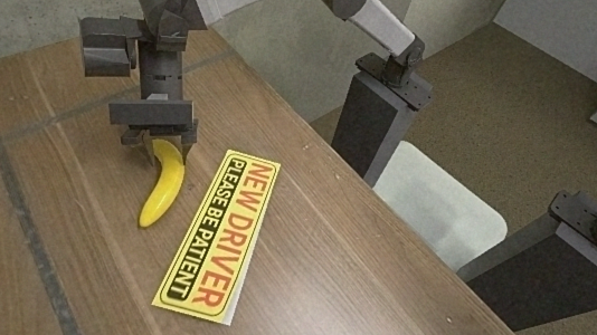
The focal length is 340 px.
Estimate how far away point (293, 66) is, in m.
1.389
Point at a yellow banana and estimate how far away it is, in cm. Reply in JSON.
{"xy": [176, 172], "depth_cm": 54.4}
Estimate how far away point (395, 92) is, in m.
0.779
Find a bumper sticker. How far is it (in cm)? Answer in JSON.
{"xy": [245, 180], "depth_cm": 58.4}
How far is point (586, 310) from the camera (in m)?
0.627
